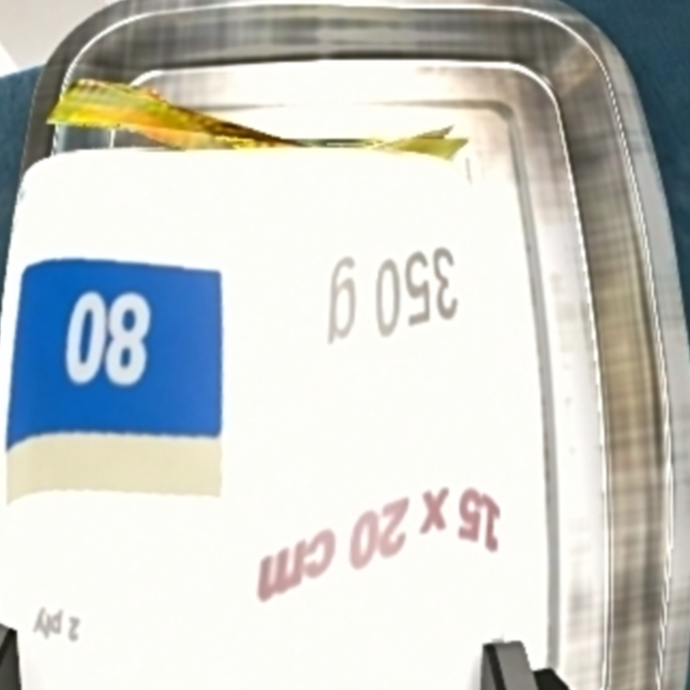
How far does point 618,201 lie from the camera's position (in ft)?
0.553

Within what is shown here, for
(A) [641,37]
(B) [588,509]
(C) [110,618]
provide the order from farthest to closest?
(A) [641,37]
(B) [588,509]
(C) [110,618]

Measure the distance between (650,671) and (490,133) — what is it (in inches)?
6.52

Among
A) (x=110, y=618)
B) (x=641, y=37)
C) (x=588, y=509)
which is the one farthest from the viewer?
(x=641, y=37)

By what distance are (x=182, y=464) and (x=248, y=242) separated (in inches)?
1.46

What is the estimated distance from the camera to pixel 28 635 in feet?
0.304

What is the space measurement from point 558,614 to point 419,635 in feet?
0.284

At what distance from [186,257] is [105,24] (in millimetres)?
119

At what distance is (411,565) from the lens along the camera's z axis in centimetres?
9.6

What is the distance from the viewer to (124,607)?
0.304ft

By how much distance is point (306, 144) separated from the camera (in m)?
0.129

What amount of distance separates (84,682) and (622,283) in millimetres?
162

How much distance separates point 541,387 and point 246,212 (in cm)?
10.5

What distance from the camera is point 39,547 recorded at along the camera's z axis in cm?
9.4

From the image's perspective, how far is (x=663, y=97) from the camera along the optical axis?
0.192m

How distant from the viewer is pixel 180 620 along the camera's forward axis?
9.3cm

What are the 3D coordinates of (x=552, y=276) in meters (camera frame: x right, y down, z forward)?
(0.060, -0.019, 0.177)

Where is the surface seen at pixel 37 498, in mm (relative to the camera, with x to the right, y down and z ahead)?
(-51, 26, 95)

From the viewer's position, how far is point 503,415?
10.7 cm

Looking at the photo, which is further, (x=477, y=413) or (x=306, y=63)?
(x=306, y=63)

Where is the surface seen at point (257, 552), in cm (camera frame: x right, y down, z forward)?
(-1.3, 3.2, 9.5)

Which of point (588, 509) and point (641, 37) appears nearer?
point (588, 509)
